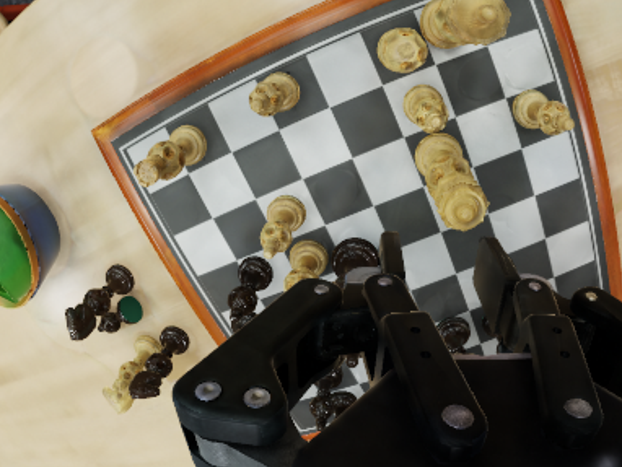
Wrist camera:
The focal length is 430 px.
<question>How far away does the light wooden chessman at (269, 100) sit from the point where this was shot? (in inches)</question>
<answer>9.4 inches</answer>
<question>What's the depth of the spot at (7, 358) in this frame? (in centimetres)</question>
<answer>48.5 centimetres</answer>
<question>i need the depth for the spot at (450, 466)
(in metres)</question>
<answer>0.067 metres</answer>
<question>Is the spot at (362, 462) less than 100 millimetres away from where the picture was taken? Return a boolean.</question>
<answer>True</answer>
